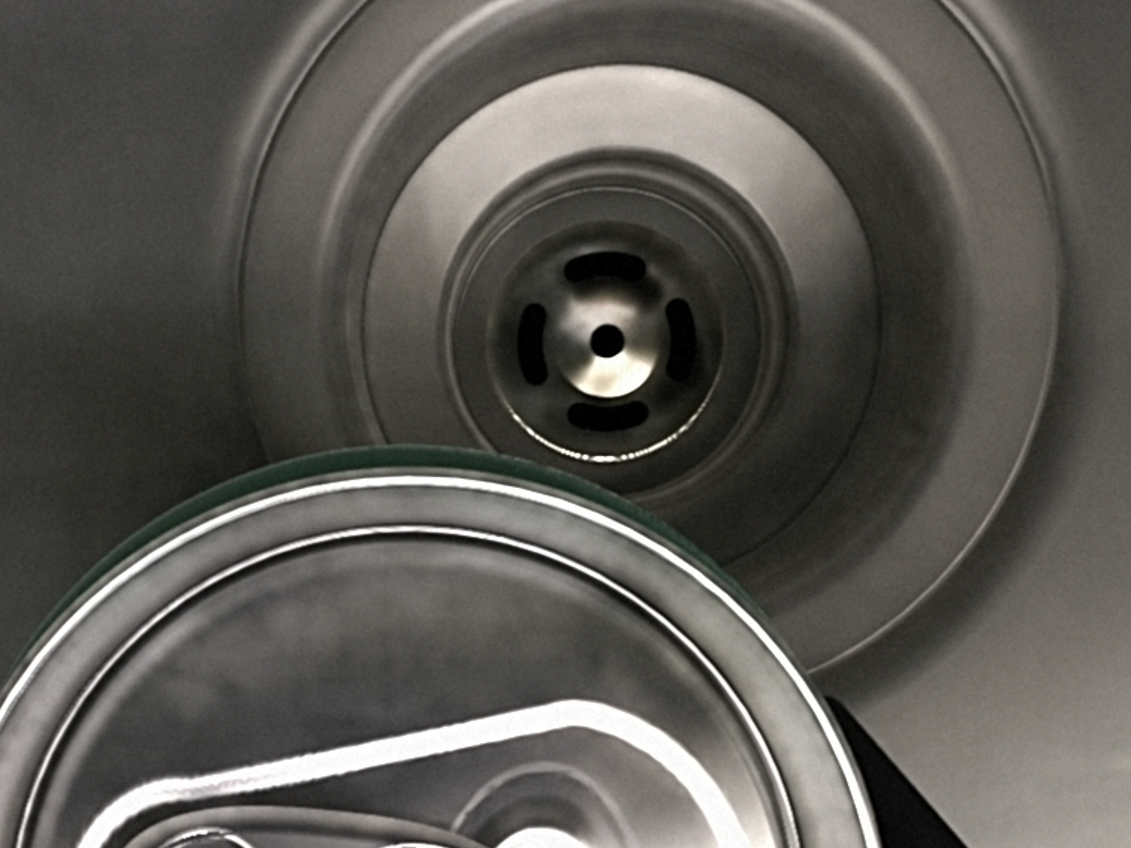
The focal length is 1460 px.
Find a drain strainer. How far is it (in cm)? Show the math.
Pixel: (603, 295)
Opposite edges: (605, 219), (605, 463)
Size in pixels = 463 - 219 = 244 px
Actual size ≈ 4.1 cm
Depth = focal length · actual size / size in pixels = 1460 · 4.1 / 244 = 24.5 cm
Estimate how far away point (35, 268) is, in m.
0.201
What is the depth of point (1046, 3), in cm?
19.8
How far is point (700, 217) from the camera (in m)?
0.248
